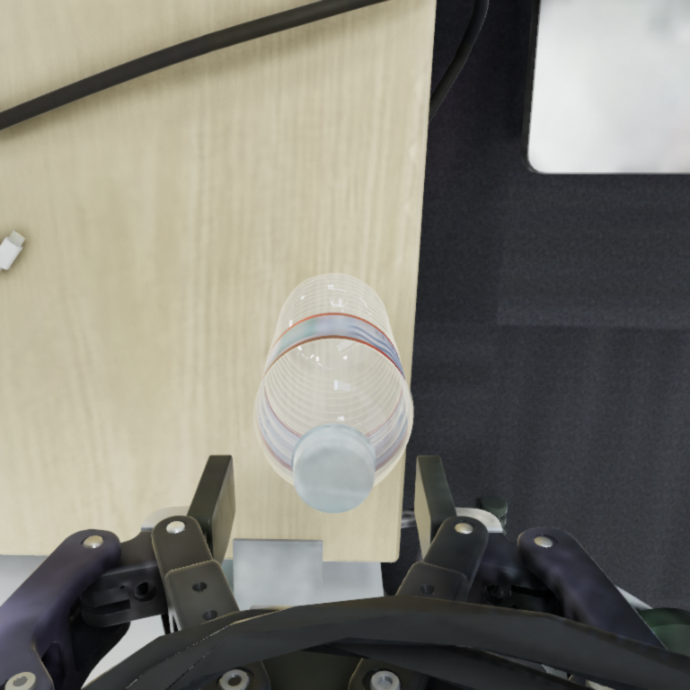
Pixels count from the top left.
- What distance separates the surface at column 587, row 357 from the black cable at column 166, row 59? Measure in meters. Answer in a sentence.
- My estimate is 1.116 metres.
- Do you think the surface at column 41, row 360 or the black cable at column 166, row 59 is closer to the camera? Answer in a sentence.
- That would be the black cable at column 166, row 59.
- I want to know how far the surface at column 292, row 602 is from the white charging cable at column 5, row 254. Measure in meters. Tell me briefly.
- Roughly 0.285 metres in a straight line.
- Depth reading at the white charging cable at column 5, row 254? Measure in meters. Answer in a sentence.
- The depth is 0.378 metres.
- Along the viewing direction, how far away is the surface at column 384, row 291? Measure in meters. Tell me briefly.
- About 0.395 metres.
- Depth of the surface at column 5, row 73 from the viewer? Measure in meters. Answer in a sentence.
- The depth is 0.355 metres.
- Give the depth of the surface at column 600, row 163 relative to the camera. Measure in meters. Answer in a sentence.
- The surface at column 600, row 163 sits about 0.473 metres away.
